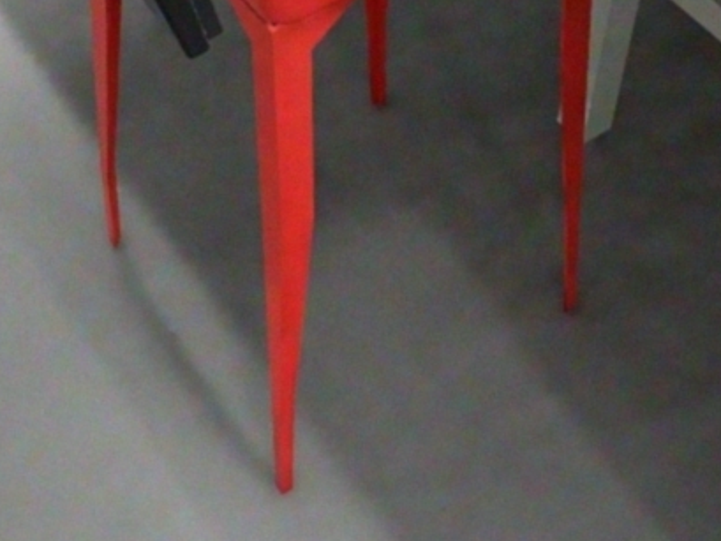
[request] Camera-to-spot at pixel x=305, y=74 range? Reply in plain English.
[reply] Close to 0.84m.
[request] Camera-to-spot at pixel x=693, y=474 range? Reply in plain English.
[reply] Close to 1.22m.
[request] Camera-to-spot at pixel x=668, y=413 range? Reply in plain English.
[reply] Close to 1.26m.
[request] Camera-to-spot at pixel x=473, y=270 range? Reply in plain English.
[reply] Close to 1.35m.
